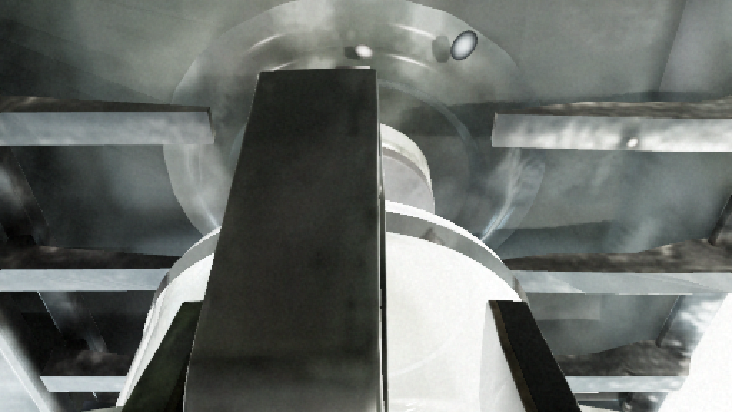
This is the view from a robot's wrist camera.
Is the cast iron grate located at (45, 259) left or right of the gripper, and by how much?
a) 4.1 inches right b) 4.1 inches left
b) 4.1 inches left
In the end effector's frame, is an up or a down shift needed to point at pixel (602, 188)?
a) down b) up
a) down
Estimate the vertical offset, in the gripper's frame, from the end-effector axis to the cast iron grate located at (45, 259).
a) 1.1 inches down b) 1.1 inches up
a) 1.1 inches down
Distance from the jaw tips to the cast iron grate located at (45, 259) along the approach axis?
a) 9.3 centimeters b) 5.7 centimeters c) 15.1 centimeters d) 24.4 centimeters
a) 9.3 centimeters
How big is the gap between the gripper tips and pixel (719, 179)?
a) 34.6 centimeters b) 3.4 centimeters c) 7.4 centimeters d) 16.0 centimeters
d) 16.0 centimeters
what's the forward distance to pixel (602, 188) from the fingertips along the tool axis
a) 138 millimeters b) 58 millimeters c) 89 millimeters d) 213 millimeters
a) 138 millimeters
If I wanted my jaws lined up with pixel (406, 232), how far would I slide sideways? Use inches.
0.5 inches right
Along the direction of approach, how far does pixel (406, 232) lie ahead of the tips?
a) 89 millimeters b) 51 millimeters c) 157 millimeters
b) 51 millimeters
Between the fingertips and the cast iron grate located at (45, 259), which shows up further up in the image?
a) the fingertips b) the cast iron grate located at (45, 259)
b) the cast iron grate located at (45, 259)
